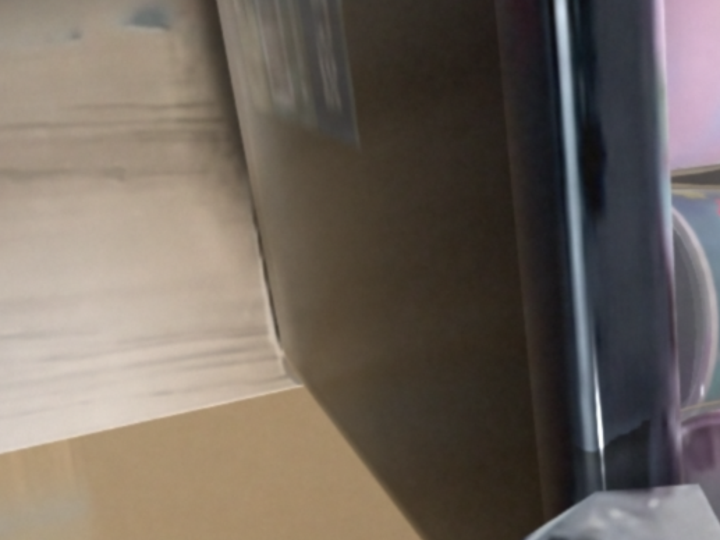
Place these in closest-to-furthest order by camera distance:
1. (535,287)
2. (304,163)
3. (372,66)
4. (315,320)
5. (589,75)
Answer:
1. (589,75)
2. (535,287)
3. (372,66)
4. (304,163)
5. (315,320)

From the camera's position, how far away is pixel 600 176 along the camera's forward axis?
0.634ft

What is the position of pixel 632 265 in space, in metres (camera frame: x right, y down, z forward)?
(0.052, -0.001, 0.201)

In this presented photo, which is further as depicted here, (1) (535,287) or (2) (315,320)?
(2) (315,320)

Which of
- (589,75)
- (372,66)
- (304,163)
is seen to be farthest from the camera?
(304,163)

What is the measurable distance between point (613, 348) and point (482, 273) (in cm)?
8.5

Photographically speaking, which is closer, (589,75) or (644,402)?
(589,75)

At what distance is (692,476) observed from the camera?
222mm

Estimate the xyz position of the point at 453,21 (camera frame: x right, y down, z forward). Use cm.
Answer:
(2.3, -6.3, 26.6)

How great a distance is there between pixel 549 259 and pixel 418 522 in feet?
0.733

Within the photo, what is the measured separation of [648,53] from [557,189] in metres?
0.028

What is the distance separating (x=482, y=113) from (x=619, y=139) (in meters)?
0.074

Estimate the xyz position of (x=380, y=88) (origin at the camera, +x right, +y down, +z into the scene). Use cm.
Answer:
(0.6, -5.7, 32.4)

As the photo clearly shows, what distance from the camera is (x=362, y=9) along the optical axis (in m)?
0.323

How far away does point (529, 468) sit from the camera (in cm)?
28.7

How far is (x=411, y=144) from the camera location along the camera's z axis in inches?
12.26

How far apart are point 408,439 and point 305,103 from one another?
0.454 ft

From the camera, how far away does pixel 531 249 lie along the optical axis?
20.6 centimetres

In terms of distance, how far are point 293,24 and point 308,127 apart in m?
0.041

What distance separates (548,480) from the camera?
0.735ft

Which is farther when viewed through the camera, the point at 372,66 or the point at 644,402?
the point at 372,66

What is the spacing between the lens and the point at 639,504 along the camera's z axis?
199 mm

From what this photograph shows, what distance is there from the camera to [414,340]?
352 millimetres
